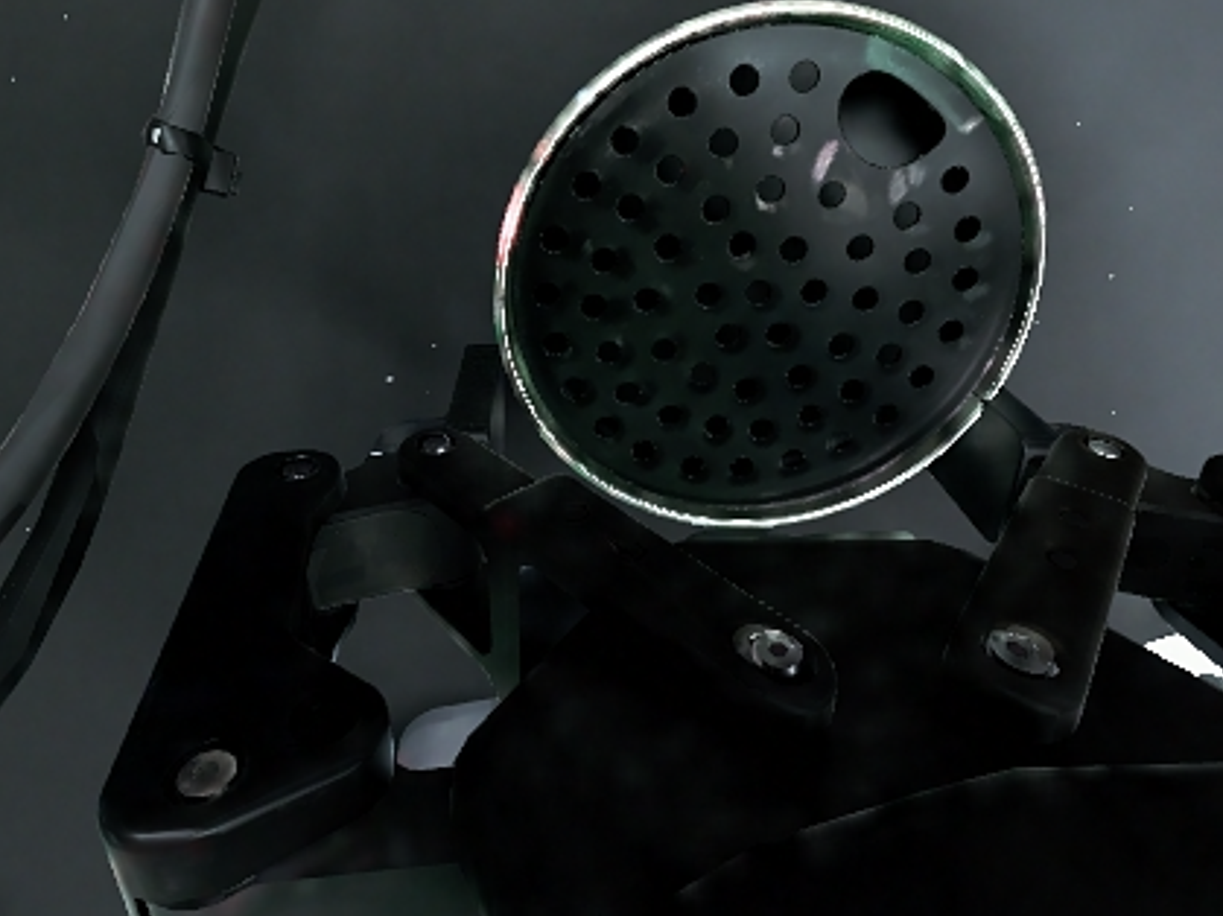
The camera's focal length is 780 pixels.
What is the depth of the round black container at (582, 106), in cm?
12.3
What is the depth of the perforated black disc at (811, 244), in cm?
12.3
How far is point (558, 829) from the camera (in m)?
0.06
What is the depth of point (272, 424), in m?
0.17
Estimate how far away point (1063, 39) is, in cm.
14.7
